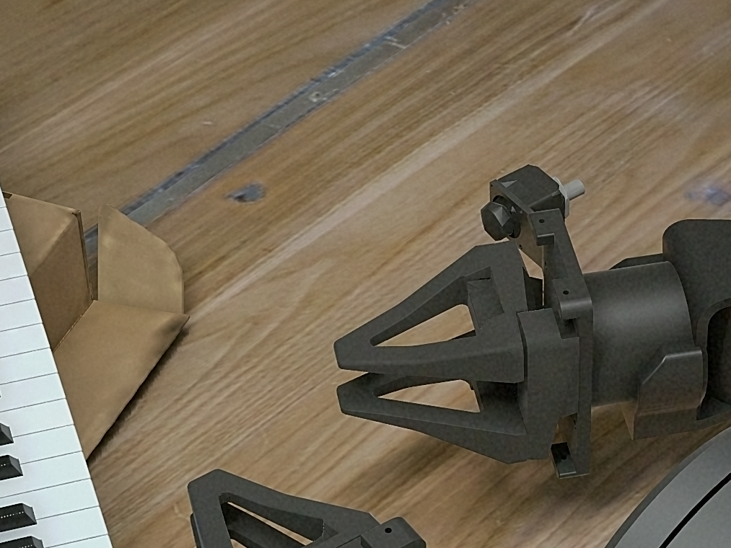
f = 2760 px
The camera depth at the point at column 719, row 54 is 1.5 meters.
The point at column 345, row 238 lies at roughly 1.4 meters from the camera.
In this image, the depth of the point at column 652, row 38 is roughly 1.5 meters.
The camera is separated from the point at column 247, row 171 by 1.4 meters.
The real-world distance between the point at column 338, row 500 and the point at column 719, row 54 is approximately 0.4 meters.
Judging by eye, the point at column 157, row 249 is 1.3 meters from the camera.
